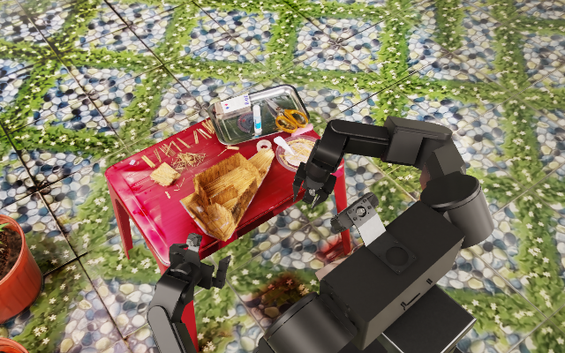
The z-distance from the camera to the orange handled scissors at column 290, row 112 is 187 centimetres.
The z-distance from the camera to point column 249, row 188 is 163 centimetres.
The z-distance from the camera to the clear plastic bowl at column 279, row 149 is 178 centimetres.
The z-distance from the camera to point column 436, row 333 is 104 centimetres.
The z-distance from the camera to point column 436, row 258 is 100 centimetres.
